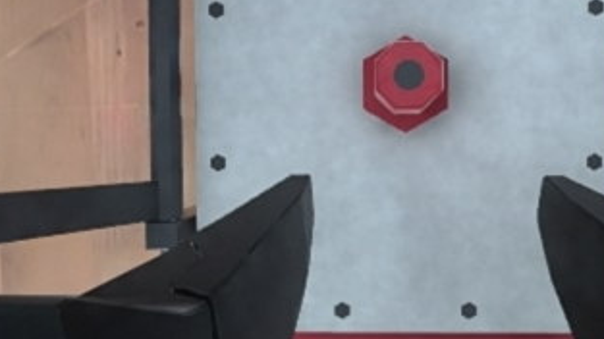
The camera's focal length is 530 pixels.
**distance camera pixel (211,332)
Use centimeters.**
Somewhere near 6.3 centimeters.

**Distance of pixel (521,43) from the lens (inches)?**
6.1 inches, roughly.

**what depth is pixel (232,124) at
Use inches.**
Depth: 6.8 inches.

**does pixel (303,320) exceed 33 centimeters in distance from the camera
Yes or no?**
No.

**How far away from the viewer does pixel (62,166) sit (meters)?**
That's 0.273 meters.

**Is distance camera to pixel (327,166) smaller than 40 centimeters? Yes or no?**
Yes.

